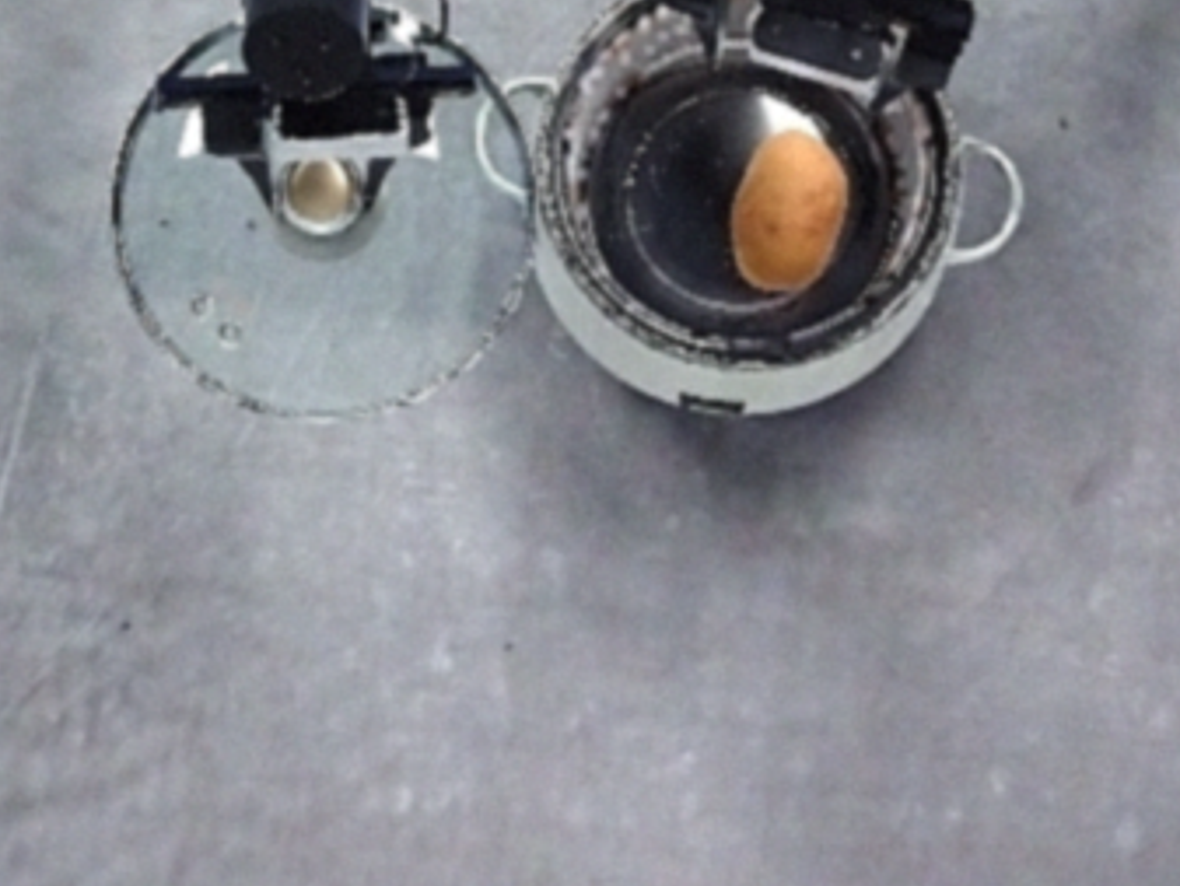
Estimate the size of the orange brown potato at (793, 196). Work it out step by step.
Actual span ~ 9.4 cm
Edge pixels: (758, 286), (818, 136)
Span in the image = sqrt((818 - 758)**2 + (286 - 136)**2) = 162 px
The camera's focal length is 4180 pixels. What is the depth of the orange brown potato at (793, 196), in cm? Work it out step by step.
Depth = focal length * actual span / span in the image = 4180 * 9.4 / 162 = 242.5 cm
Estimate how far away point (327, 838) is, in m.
2.40
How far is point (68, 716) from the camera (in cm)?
241.5
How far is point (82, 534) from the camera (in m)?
2.43
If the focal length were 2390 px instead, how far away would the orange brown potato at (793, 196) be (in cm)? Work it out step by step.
Depth = focal length * actual span / span in the image = 2390 * 9.4 / 162 = 138.7 cm
